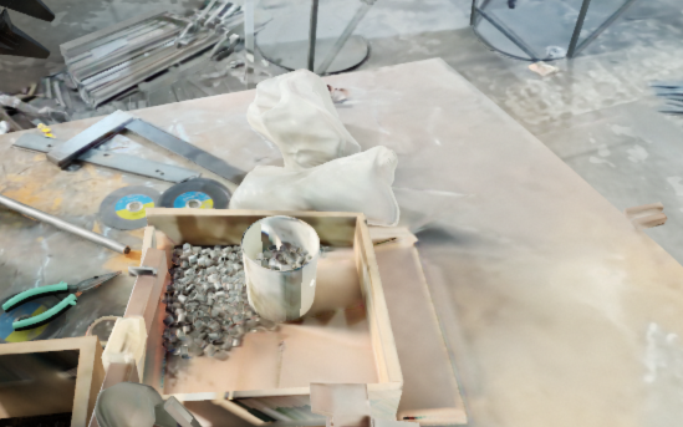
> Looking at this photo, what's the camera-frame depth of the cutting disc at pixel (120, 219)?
About 103.4cm.
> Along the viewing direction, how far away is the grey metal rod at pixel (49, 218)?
About 100.8cm.
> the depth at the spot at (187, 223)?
About 96.6cm.
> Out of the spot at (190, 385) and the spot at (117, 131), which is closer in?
The spot at (190, 385).
